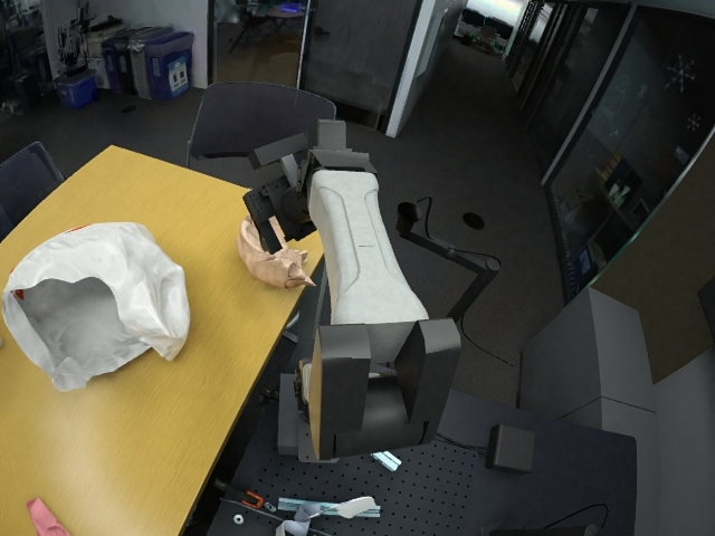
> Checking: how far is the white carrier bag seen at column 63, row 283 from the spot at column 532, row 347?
about 83.8 inches
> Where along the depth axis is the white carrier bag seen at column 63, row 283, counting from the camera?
about 22.3 inches
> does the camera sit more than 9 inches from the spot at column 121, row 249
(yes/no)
yes
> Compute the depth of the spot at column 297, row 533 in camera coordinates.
about 19.2 inches
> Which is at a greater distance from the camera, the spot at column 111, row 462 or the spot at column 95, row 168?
the spot at column 95, row 168
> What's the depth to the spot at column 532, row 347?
about 70.0 inches
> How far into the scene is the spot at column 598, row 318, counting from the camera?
about 50.9 inches
